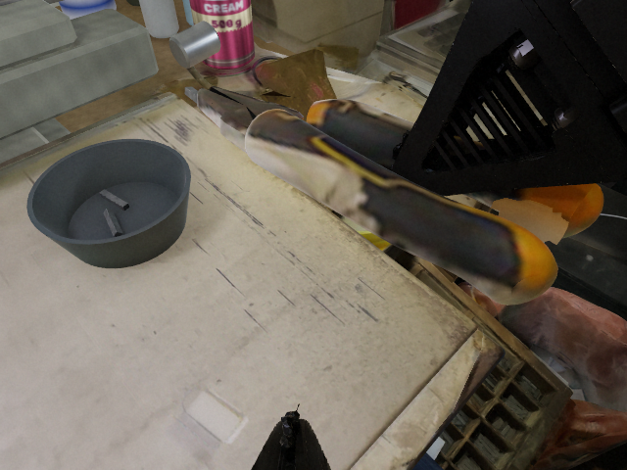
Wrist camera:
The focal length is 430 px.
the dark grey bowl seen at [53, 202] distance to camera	260 mm
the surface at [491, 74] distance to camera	136 mm
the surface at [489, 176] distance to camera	146 mm
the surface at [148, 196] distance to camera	286 mm
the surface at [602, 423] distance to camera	570 mm
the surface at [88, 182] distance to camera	281 mm
